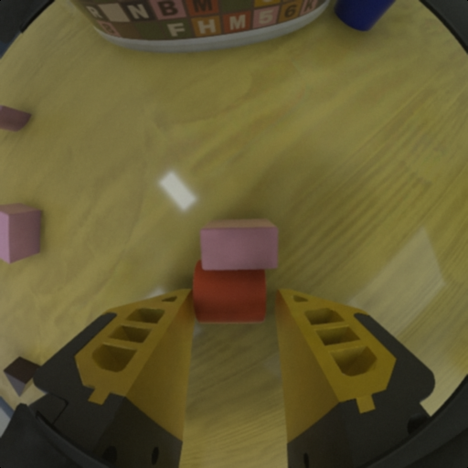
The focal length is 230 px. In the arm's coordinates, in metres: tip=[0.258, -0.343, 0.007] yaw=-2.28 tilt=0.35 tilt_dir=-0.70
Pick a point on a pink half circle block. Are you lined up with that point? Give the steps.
Pink half circle block: pixel (12, 115)
Spot straight below the gripper: (234, 282)
Gap right in the picture ≈ -0.140 m
Gap up in the picture ≈ 0.105 m
Picture right, in the arm's axes = (cos(yaw), sin(yaw)) = (cos(-2.28), sin(-2.28)) = (-0.651, -0.759)
Picture up, in the arm's axes = (-sin(yaw), cos(yaw)) = (0.759, -0.651)
Move = gap right × picture right + gap up × picture up = -0.140 × (-0.651, -0.759) + 0.105 × (0.759, -0.651) = (0.171, 0.038) m
Target = tip + move = (0.258, -0.343) + (0.171, 0.038) = (0.429, -0.305) m
Length of the move = √(0.171² + 0.038²) = 0.175 m
Lined up (within 0.02 m)? 0.175 ≥ 0.02, so no
